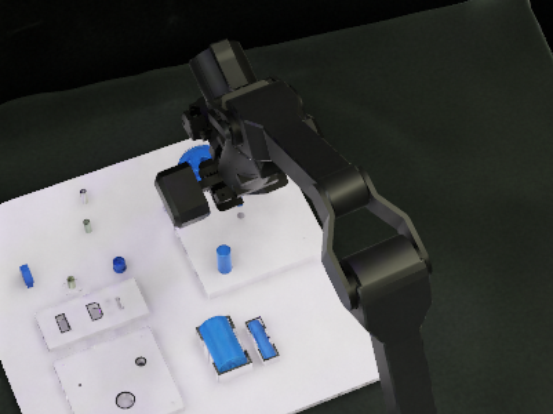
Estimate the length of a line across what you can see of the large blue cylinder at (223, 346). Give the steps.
Physical size ~ 6.0 cm
Endpoints: (209, 318), (233, 366)
Apparent size = sqrt((233 - 209)**2 + (366 - 318)**2) = 54 px
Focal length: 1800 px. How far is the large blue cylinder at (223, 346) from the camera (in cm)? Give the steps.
Depth = focal length * physical size / apparent size = 1800 * 6.0 / 54 = 200.0 cm
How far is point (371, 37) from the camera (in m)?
2.230
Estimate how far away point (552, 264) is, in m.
2.063
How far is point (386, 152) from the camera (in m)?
2.138
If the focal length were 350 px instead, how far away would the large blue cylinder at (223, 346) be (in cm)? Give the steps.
Depth = focal length * physical size / apparent size = 350 * 6.0 / 54 = 38.9 cm
